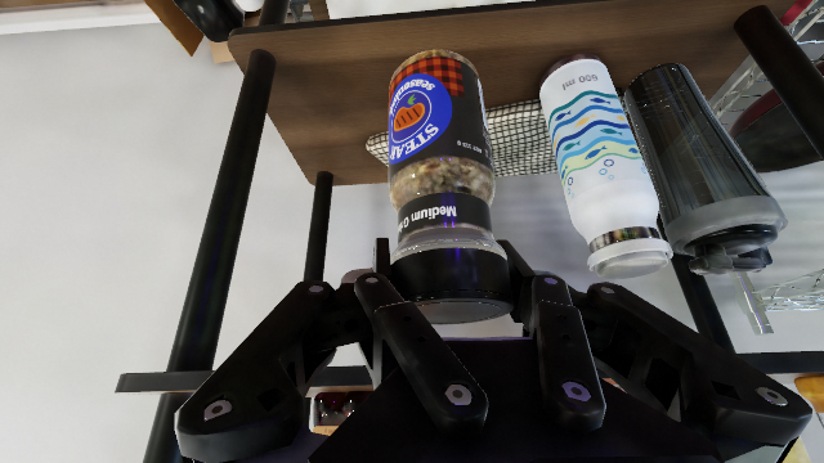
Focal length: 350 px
tool tip to the dark grey shaker bottle located at (685, 127) (mm):
364
gripper tip distance to the spice bottle located at (446, 107) (mm):
70
claw tip to the white water bottle located at (577, 90) distance (mm):
311
